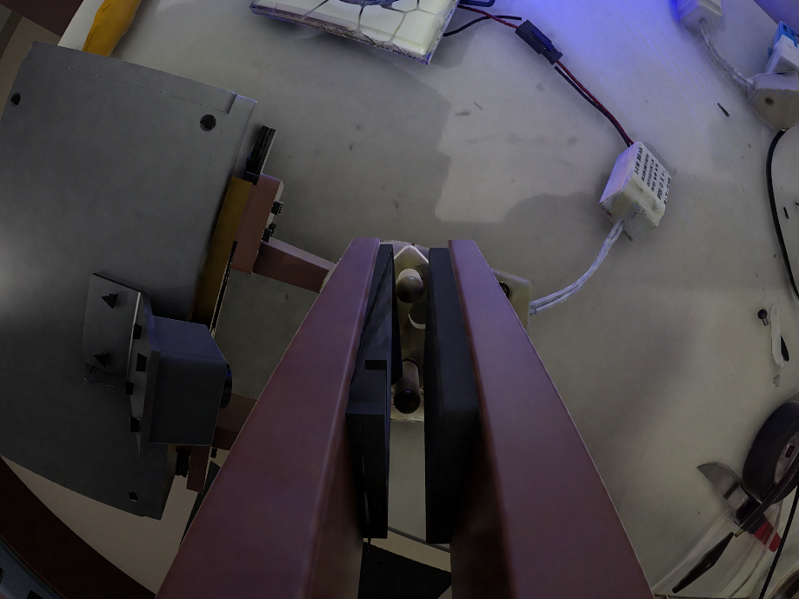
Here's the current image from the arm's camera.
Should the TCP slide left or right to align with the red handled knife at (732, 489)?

To center on the red handled knife at (732, 489), the arm must translate right.

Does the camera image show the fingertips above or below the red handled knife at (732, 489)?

The fingertips appear above the red handled knife at (732, 489) in the camera image.

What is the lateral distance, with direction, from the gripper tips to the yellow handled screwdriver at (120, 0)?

Laterally, the yellow handled screwdriver at (120, 0) lies away from the gripper tips by 15.2 centimetres left.

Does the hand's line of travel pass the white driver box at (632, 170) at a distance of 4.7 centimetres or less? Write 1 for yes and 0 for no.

0

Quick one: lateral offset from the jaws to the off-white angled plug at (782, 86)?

Measured left/right from the fingertips, the off-white angled plug at (782, 86) sits 18.6 centimetres right.

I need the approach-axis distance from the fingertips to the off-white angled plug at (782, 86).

Looking down the gripper's axis, the fingertips are behind the off-white angled plug at (782, 86) by 9.2 centimetres.

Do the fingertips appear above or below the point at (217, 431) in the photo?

The fingertips appear above the point at (217, 431) in the photo.

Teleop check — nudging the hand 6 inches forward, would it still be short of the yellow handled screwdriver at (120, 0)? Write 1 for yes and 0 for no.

0

